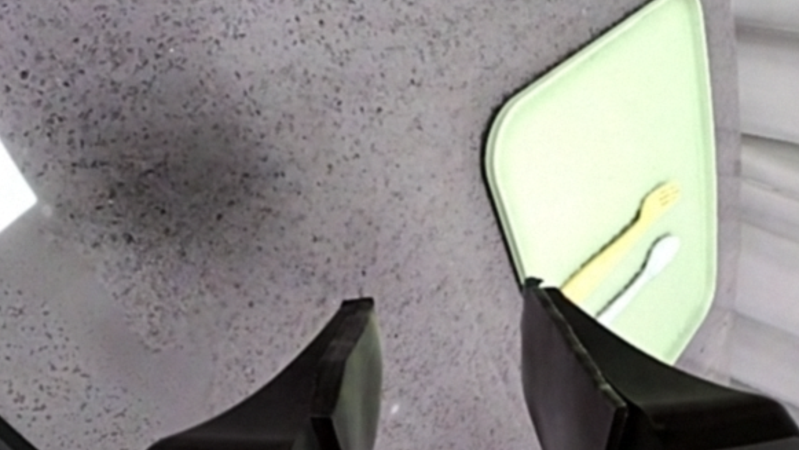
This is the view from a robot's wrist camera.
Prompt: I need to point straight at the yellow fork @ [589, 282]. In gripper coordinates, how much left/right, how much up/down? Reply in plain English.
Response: In the gripper's own frame, pointing the fingers straight at the yellow fork @ [589, 282] calls for a shift of 0.11 m right and 0.11 m down.

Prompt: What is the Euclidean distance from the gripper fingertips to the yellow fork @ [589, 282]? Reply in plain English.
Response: The separation between the fingertips and the yellow fork @ [589, 282] measures 0.27 m.

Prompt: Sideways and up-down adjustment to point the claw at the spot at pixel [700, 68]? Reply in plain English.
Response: To aim the arm at the spot at pixel [700, 68], jog it 0.23 m right and 0.04 m up.

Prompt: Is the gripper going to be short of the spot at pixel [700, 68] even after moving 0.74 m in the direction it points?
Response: No.

